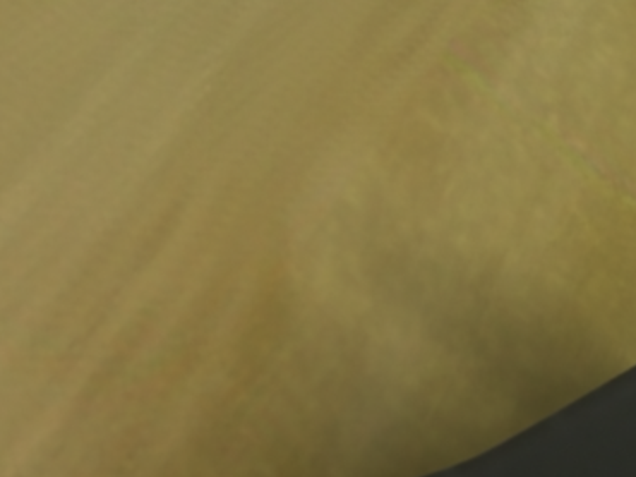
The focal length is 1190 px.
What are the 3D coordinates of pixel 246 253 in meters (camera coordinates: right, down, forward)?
(-0.012, 0.002, 0.199)

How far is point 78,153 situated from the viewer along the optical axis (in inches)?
7.43

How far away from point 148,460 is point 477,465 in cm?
8.4

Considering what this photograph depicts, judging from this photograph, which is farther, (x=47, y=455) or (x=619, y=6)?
(x=619, y=6)

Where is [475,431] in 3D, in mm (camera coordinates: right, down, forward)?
(28, 34, 212)

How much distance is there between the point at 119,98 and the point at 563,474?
0.381 ft

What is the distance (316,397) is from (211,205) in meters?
0.036

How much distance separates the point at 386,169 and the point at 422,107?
0.057 ft

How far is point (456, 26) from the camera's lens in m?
0.241

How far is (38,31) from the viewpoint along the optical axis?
192 mm

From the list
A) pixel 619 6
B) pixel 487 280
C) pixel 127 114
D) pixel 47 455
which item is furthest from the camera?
pixel 619 6

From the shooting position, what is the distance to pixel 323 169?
21.2cm

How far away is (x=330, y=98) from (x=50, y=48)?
2.08 inches

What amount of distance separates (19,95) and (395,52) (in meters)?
0.077

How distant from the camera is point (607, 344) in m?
0.234

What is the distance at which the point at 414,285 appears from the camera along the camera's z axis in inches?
8.45

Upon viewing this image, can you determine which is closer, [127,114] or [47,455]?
[47,455]

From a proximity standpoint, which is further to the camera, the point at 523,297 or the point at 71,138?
the point at 523,297

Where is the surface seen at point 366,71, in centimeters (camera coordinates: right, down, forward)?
(0.9, -3.2, 22.5)

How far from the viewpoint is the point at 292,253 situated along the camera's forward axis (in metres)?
0.203

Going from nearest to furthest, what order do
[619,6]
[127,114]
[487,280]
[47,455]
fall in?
[47,455], [127,114], [487,280], [619,6]

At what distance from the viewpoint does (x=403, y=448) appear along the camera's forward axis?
20.3 centimetres

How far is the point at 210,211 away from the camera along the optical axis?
0.198m
